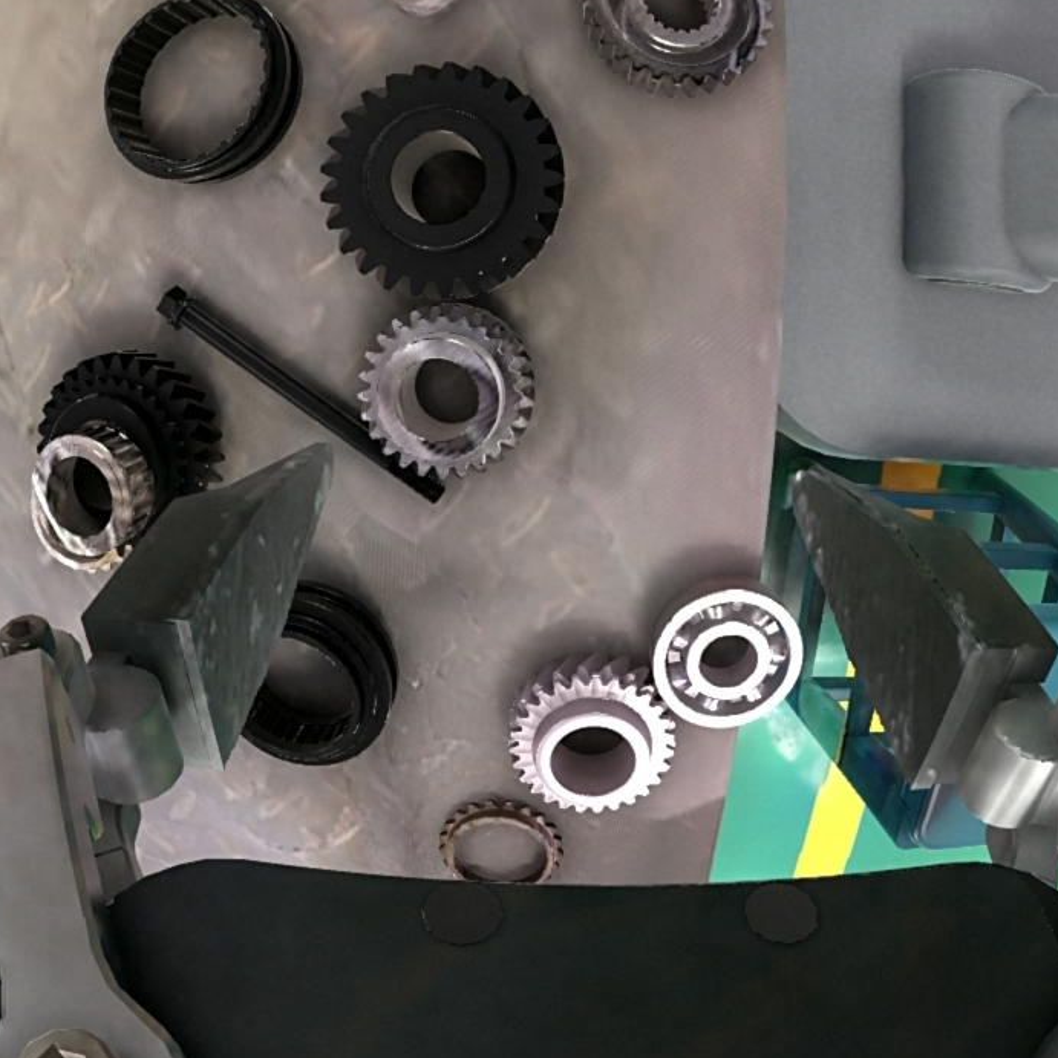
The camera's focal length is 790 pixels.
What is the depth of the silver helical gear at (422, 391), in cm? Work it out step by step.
True size ≈ 5.4 cm
Edges: (358, 391), (535, 391)
Size in the image = 535 - 358 = 177 px
Depth = focal length × true size / size in the image = 790 × 5.4 / 177 = 24.1 cm
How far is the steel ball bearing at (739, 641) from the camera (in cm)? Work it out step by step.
True size ≈ 5.1 cm
Edges: (658, 690), (788, 612)
Size in the image = √((788 - 658)² + (690 - 612)²) = 152 px
Depth = focal length × true size / size in the image = 790 × 5.1 / 152 = 26.5 cm
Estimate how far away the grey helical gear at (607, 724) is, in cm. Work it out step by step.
True size ≈ 5.8 cm
Edges: (511, 763), (664, 702)
Size in the image = √((664 - 511)² + (763 - 702)²) = 165 px
Depth = focal length × true size / size in the image = 790 × 5.8 / 165 = 27.8 cm
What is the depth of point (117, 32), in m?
0.221
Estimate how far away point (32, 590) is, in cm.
28.9
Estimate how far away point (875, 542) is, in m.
0.095
